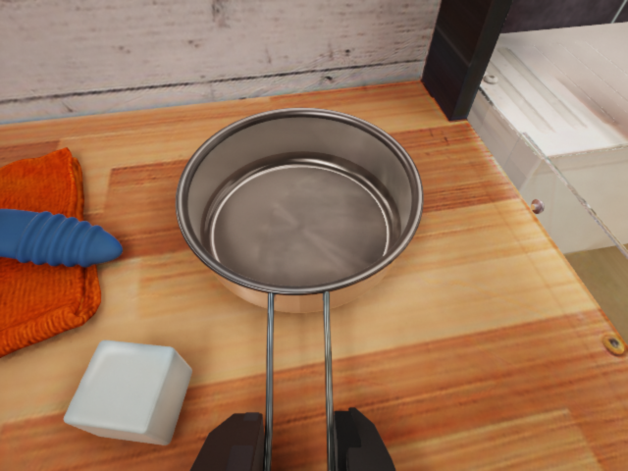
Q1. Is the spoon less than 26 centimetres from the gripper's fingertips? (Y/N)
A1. Y

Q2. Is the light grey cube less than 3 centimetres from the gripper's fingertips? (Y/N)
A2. N

